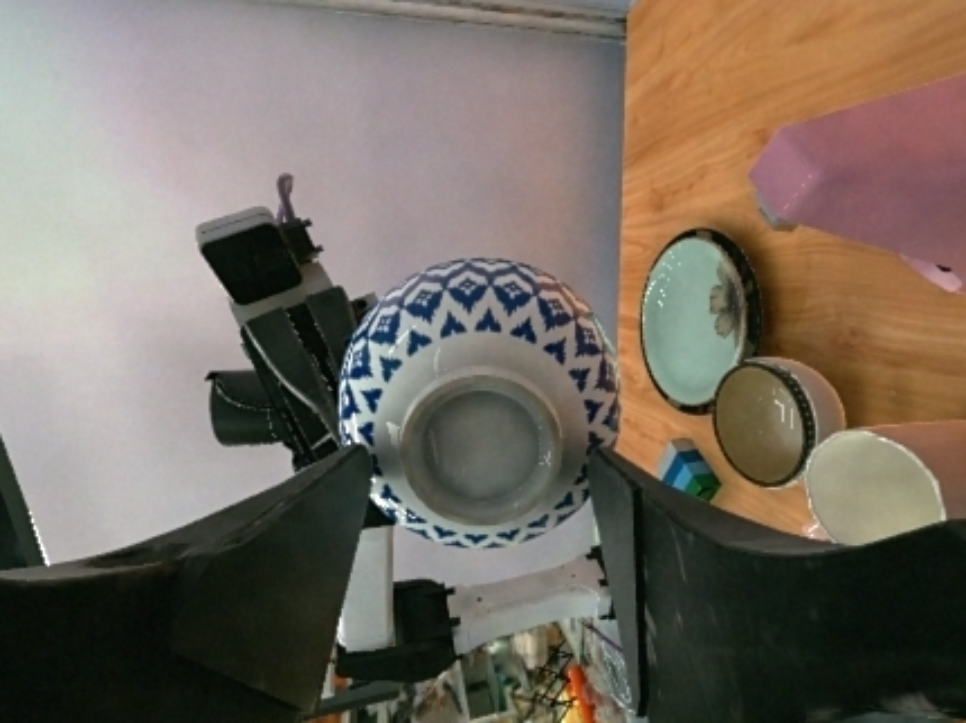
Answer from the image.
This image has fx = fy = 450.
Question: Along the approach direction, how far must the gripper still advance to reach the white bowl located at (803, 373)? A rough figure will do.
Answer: 6 in

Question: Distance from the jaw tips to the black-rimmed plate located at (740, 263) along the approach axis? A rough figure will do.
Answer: 12 in

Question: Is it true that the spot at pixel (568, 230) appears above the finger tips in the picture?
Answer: yes

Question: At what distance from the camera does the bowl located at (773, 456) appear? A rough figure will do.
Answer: 17 in

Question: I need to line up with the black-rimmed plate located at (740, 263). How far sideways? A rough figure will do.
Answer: 10 in to the right

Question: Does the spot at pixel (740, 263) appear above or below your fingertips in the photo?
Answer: above

